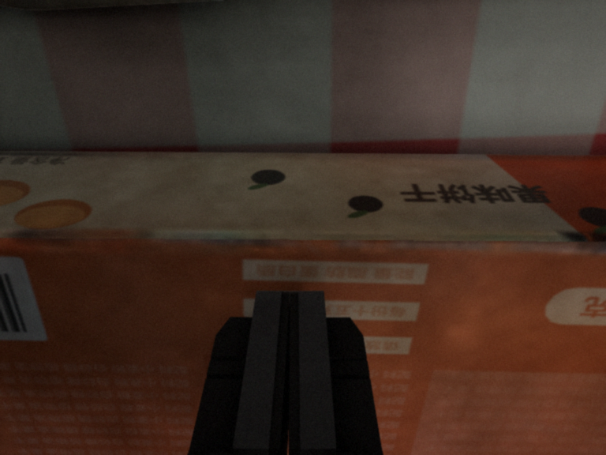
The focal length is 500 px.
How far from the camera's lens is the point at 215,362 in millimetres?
87

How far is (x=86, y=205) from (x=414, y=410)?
10.8cm

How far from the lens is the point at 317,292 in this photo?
0.321 feet

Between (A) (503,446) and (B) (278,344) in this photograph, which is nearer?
(B) (278,344)

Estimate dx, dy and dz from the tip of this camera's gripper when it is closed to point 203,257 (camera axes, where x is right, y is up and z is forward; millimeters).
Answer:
(-21, 17, 17)

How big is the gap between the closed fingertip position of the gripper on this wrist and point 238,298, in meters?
0.028

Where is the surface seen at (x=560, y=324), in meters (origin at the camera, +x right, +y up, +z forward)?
(0.066, -0.025, 0.129)

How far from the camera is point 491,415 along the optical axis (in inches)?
5.83

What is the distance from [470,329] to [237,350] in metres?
0.068

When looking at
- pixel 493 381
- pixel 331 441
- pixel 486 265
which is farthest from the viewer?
pixel 493 381

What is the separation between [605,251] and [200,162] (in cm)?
11.0

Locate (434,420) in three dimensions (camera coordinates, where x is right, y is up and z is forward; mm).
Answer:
(39, -58, 149)

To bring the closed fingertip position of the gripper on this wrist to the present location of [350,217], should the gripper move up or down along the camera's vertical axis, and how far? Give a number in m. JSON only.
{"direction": "up", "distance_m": 0.027}

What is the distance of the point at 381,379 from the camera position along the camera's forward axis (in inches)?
5.50

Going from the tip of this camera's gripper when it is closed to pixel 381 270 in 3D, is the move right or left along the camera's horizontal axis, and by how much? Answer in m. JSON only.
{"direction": "right", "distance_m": 0.021}

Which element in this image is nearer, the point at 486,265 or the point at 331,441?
the point at 331,441

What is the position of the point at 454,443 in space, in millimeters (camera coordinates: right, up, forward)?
(47, -67, 155)

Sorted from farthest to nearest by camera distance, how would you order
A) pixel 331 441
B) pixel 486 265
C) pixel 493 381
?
pixel 493 381 → pixel 486 265 → pixel 331 441

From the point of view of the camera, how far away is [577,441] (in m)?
0.155

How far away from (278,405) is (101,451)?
111 millimetres

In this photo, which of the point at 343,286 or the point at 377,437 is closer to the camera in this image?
the point at 377,437

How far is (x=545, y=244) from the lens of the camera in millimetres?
116

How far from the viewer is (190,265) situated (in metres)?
0.119

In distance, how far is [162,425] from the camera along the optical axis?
0.493 ft

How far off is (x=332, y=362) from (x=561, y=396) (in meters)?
0.093

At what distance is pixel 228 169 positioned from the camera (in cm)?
14.6

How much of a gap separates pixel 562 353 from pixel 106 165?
139 millimetres
